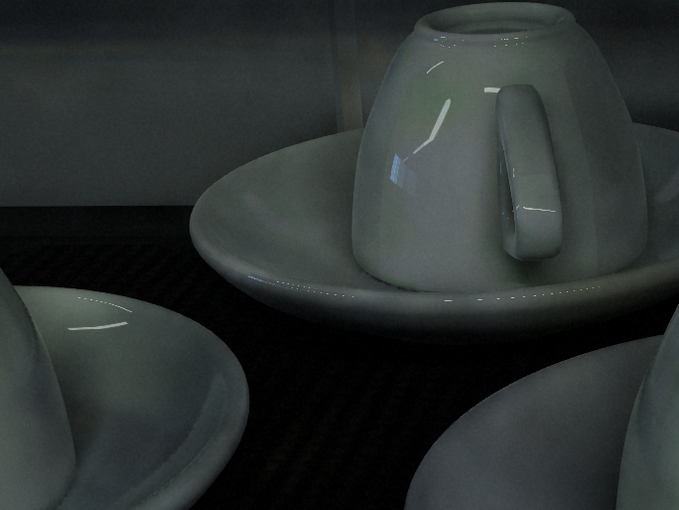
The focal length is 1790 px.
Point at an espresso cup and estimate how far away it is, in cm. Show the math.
Position in the image: (552, 153)
Edge pixels: (358, 156), (636, 136)
Apparent span = √((636 - 358)² + (156 - 136)²) = 279 px
Real span ≈ 5.7 cm
Distance = focal length × real span / apparent span = 1790 × 5.7 / 279 = 36.6 cm
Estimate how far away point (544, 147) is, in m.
0.337
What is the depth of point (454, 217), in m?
0.353
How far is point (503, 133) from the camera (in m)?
0.341
